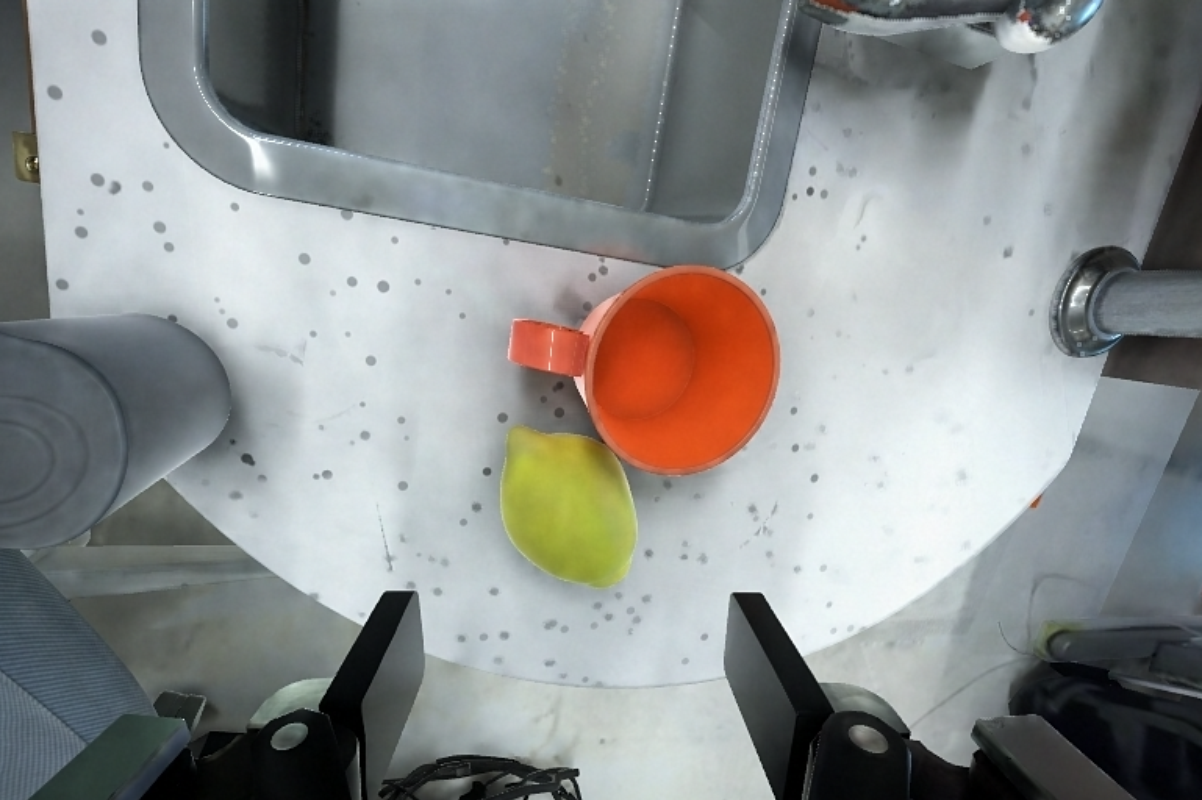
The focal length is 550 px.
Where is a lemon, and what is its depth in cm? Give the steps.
Pixel: (571, 503)
Opposite edges: (557, 577), (580, 435)
Size in pixels = √((580 - 557)² + (577 - 435)²) = 144 px
Real size ≈ 4.5 cm
Depth = focal length · real size / size in pixels = 550 · 4.5 / 144 = 17.2 cm
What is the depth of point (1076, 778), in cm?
6.9
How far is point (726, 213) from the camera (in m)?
0.189
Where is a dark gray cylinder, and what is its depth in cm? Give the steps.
Pixel: (143, 389)
Opposite edges: (27, 320), (42, 548)
Size in pixels = √((42 - 27)² + (548 - 320)²) = 228 px
Real size ≈ 4.4 cm
Depth = focal length · real size / size in pixels = 550 · 4.4 / 228 = 10.6 cm
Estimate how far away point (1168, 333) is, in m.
0.203
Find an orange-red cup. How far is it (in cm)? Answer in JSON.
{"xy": [704, 342], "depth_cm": 18.4}
